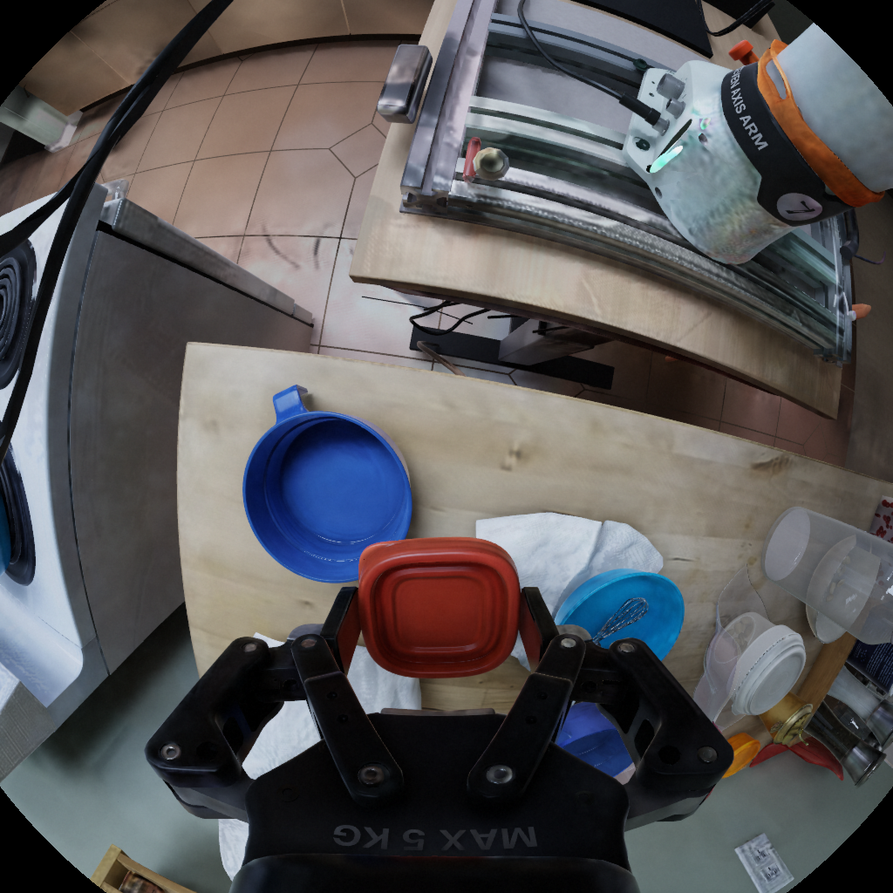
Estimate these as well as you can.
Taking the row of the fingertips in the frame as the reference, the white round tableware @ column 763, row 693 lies below it.
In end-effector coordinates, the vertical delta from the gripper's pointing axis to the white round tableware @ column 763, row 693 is 168 mm down.
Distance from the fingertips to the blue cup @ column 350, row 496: 128 mm.
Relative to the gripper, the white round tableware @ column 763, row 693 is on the right.
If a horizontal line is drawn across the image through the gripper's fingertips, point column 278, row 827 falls below it.
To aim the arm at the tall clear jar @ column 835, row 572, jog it 319 mm right and 39 mm down.
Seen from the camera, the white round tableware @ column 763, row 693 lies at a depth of 219 mm.
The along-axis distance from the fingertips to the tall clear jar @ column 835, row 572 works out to 23 mm.
